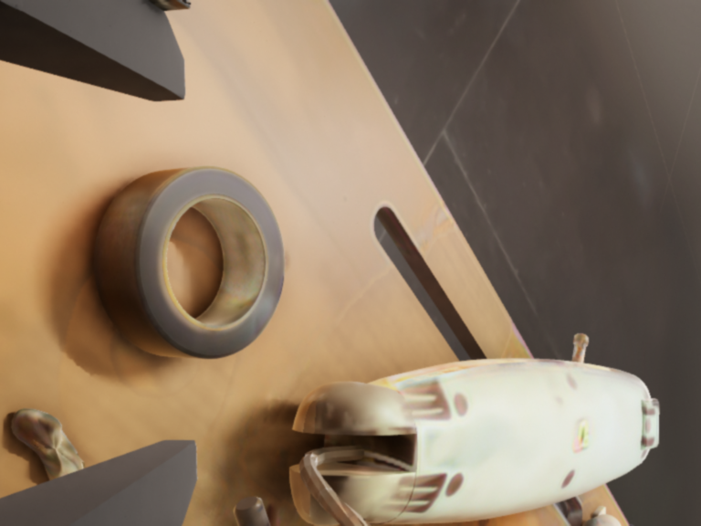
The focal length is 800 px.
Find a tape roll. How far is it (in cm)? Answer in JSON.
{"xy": [150, 299], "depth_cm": 21.4}
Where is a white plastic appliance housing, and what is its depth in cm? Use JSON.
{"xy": [502, 456], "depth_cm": 32.4}
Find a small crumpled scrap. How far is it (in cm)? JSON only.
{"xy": [53, 453], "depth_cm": 20.5}
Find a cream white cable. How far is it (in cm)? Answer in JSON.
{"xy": [338, 505], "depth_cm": 22.1}
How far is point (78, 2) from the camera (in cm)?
13.2
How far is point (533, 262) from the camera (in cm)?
161.3
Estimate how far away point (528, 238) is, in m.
1.59
